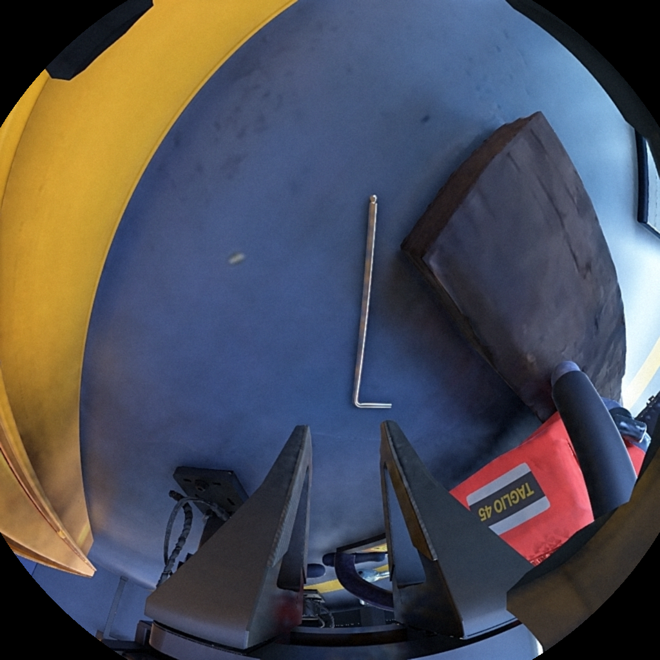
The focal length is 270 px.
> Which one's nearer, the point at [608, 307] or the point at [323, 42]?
The point at [323, 42]
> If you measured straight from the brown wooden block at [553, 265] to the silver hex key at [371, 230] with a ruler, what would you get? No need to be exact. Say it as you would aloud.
Four inches
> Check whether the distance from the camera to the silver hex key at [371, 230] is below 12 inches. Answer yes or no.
Yes
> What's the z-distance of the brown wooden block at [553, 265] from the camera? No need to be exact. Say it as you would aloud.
Four inches
